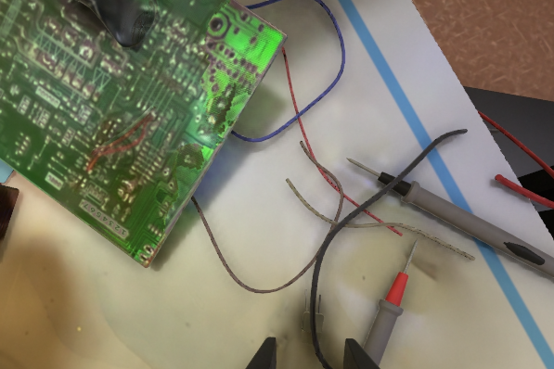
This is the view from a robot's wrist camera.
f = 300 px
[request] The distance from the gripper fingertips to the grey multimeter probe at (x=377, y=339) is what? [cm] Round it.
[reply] Approximately 7 centimetres.
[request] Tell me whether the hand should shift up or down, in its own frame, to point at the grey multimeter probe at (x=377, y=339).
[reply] Down.
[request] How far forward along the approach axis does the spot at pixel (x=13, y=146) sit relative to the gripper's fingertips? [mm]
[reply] Approximately 80 millimetres.
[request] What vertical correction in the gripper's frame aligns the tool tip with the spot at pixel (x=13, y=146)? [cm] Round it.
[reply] Up by 6 centimetres.
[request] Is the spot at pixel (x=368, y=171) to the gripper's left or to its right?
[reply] Right.
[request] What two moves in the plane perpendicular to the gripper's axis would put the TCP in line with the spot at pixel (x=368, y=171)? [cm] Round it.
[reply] Right by 4 centimetres, up by 4 centimetres.
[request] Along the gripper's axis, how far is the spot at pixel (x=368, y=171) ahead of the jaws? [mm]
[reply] Approximately 90 millimetres.
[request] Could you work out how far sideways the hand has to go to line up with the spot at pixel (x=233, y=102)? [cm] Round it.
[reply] Left by 4 centimetres.
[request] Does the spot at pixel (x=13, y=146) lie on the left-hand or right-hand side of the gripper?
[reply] Left.
